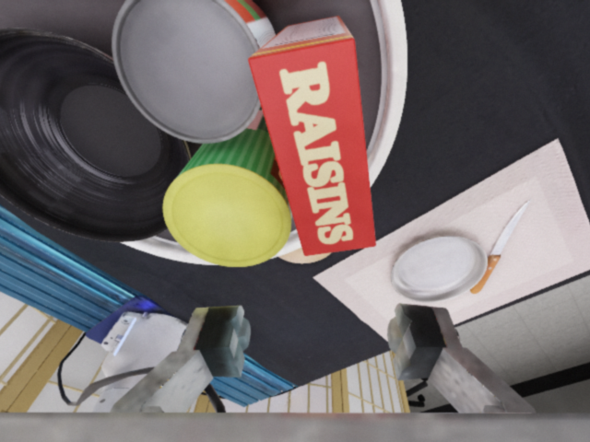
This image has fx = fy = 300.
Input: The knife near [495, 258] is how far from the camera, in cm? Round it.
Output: ~50 cm
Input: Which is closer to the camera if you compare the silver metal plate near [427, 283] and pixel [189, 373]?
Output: pixel [189, 373]
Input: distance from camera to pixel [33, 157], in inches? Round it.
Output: ~9 in
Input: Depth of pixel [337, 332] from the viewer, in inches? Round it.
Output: ~27 in
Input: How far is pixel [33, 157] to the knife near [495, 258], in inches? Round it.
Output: ~24 in
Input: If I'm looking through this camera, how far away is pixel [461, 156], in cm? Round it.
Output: ~41 cm
